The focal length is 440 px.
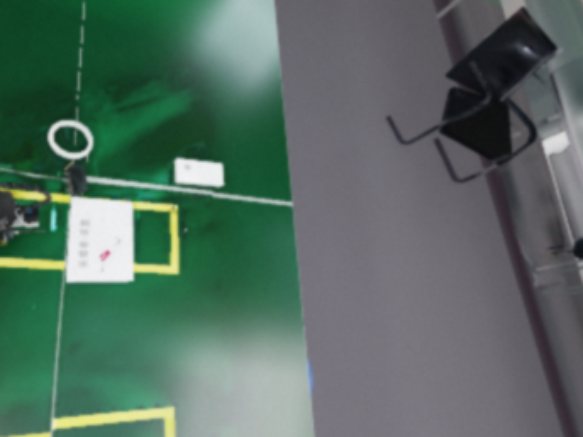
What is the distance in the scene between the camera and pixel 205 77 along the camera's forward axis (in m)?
1.342

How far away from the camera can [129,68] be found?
1199 millimetres

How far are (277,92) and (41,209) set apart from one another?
858mm

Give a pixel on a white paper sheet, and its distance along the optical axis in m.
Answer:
(92, 227), 1.004 m

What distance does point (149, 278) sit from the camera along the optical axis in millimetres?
1050

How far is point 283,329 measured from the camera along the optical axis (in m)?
1.223

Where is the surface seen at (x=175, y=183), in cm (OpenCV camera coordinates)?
(-32.6, -9.6, 117.0)

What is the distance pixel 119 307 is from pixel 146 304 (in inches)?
2.62

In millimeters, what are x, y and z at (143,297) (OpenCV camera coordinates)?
(-368, 193, 1026)

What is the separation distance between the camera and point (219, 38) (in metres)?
1.422

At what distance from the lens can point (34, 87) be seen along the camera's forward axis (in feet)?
3.372

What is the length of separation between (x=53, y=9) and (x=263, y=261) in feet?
2.996

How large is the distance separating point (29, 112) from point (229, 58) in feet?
2.169

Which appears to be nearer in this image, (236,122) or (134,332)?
(134,332)

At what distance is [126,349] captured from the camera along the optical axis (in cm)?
96.8

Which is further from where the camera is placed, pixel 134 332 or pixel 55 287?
pixel 134 332

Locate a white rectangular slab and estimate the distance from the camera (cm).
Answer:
[188, 175], 117.4 cm

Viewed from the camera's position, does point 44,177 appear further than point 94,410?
Yes

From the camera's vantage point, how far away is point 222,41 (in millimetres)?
1426
